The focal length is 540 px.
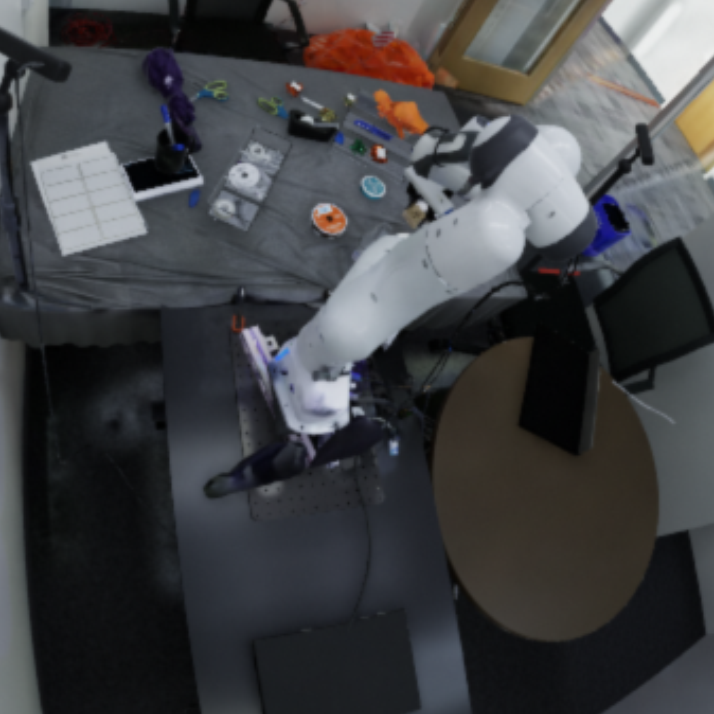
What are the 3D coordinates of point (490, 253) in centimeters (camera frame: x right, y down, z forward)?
(16.9, -12.6, 65.3)

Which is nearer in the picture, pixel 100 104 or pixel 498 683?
pixel 100 104

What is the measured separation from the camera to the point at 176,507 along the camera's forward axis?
1022 millimetres

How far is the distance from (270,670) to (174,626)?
75.4 cm

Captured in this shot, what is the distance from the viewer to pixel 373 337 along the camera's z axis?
0.813m

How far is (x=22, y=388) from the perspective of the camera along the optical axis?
1.485 metres

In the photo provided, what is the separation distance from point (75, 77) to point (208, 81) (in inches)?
16.78

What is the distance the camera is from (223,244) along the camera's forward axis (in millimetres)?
1287

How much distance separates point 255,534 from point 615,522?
1094 mm

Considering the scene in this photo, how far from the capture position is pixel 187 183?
1.293 m

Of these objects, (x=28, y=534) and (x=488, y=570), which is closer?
(x=488, y=570)

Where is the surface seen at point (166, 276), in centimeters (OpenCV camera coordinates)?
(-44.6, -18.3, 119.4)

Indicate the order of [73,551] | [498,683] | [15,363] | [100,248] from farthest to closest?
[498,683] > [73,551] > [15,363] > [100,248]

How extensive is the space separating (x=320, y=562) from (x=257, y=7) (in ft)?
7.293

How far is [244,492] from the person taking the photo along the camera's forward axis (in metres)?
1.091

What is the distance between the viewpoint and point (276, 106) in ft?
5.030

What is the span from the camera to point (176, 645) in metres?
1.513
